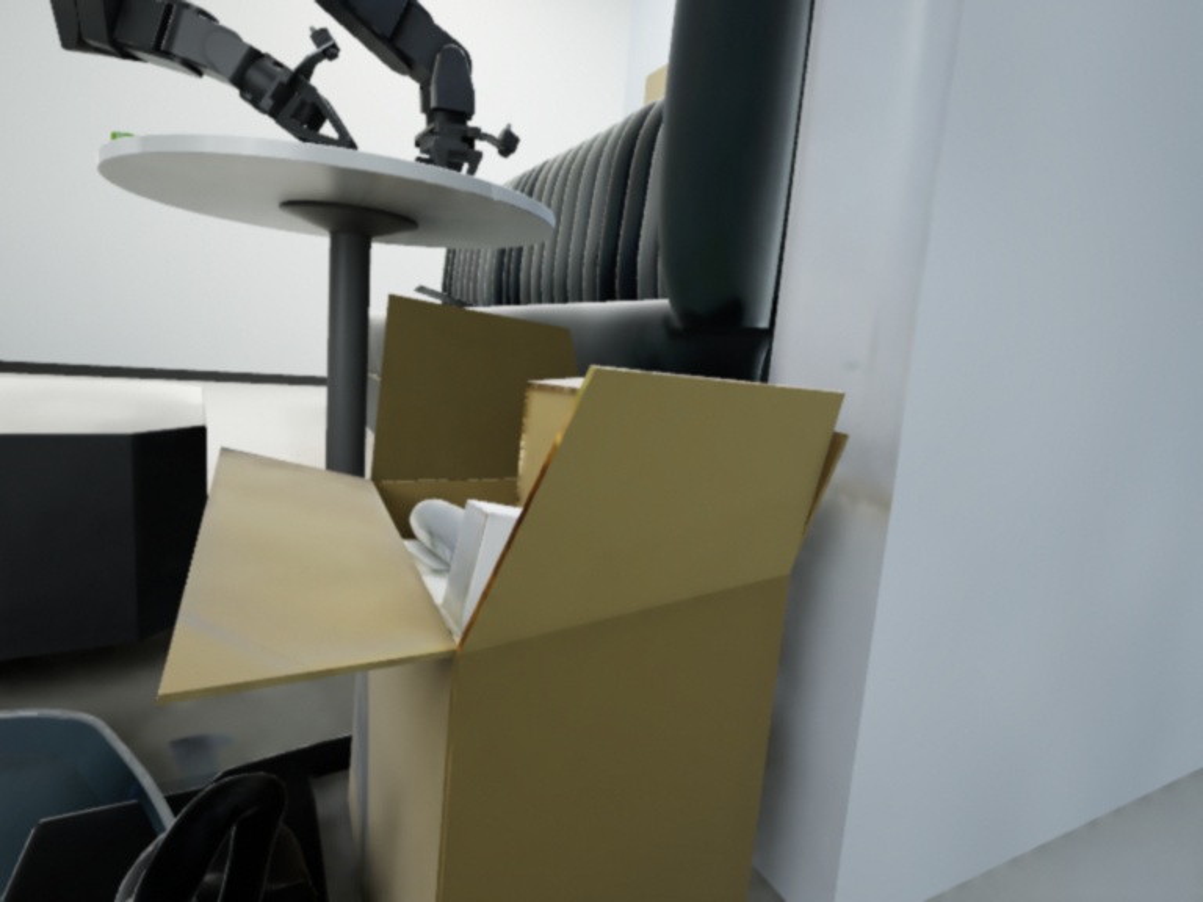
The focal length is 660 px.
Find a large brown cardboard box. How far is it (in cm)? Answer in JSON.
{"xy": [625, 528], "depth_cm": 28.2}
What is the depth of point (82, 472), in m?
0.61
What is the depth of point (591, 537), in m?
0.27
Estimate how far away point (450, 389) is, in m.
0.56
